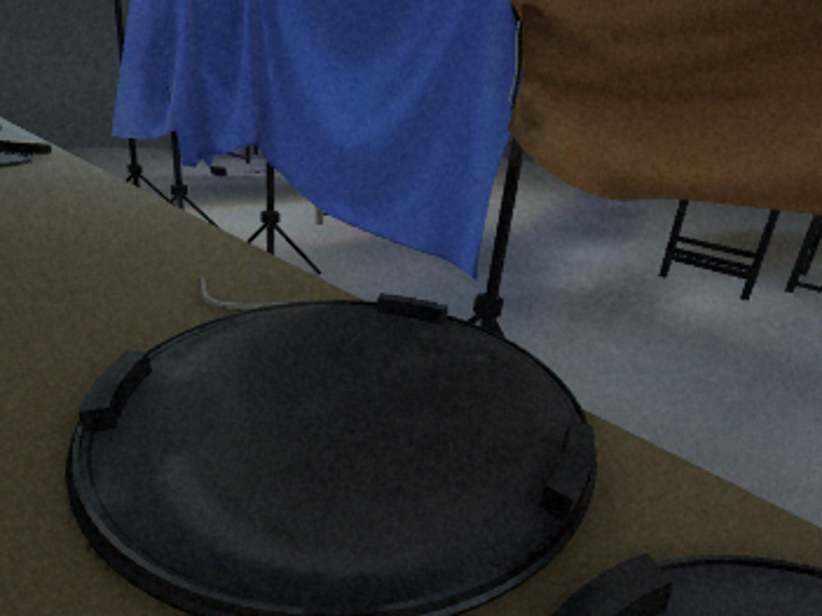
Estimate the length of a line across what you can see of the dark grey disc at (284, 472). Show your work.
Physical span ≈ 17.2 cm
Edge pixels: (68, 494), (594, 443)
Apparent span = √((594 − 68)² + (494 − 443)²) = 528 px
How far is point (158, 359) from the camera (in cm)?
22.0
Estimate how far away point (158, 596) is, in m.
0.117
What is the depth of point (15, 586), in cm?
11.8
